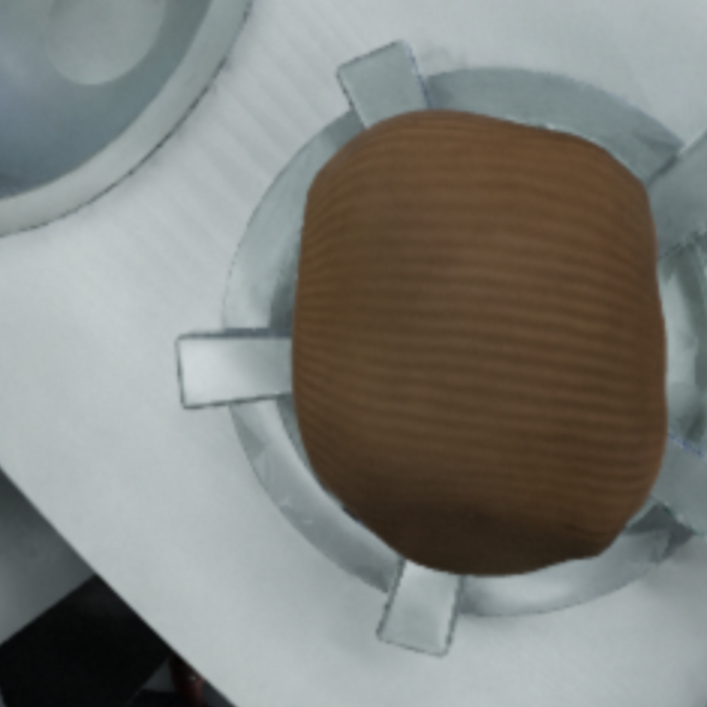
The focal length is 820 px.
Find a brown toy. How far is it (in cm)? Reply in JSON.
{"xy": [446, 281], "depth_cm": 10.5}
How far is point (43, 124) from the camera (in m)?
0.254
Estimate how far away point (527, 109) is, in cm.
17.7
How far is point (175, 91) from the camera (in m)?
0.193
